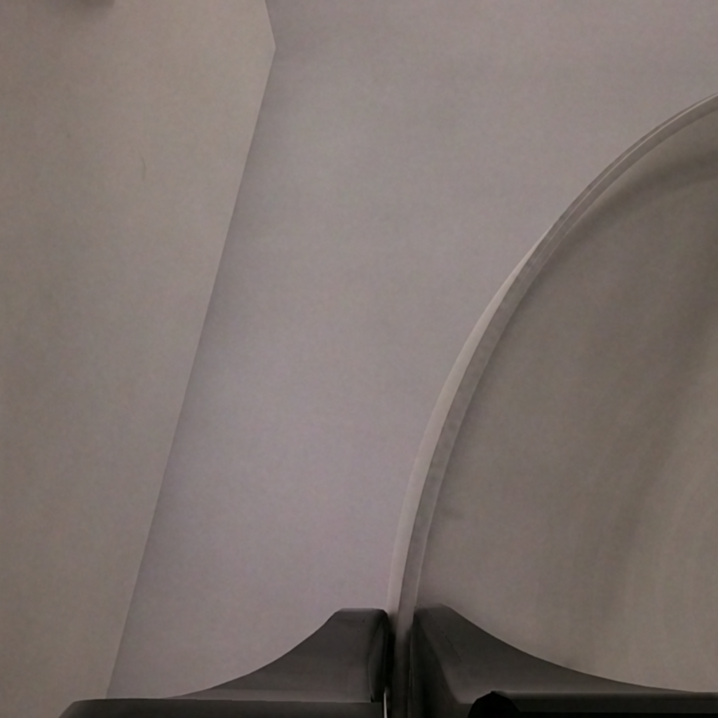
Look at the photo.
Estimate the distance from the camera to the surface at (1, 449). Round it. 28 cm
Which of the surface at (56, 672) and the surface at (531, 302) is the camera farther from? the surface at (56, 672)
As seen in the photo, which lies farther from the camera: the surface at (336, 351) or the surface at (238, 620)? the surface at (336, 351)
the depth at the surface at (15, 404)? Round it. 29 cm
